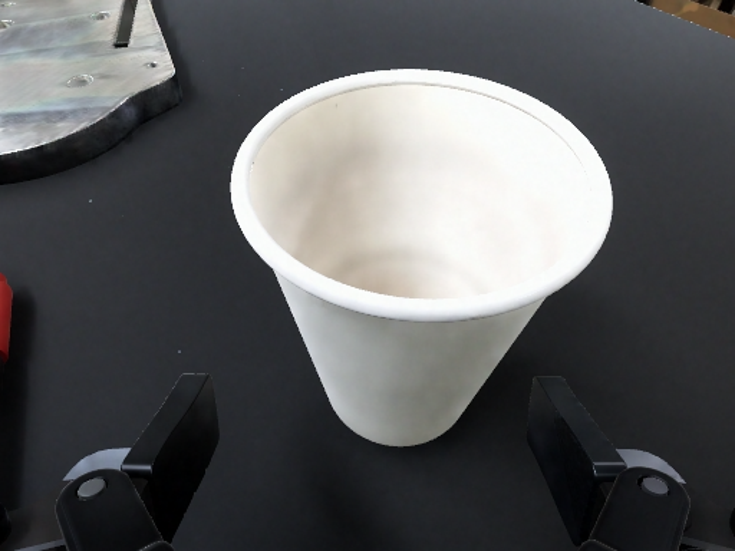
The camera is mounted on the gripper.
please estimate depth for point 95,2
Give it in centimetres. Approx. 38.8 centimeters
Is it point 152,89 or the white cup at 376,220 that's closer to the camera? The white cup at 376,220
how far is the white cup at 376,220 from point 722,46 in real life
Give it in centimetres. Approx. 38.3 centimeters
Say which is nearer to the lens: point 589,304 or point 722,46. Point 589,304
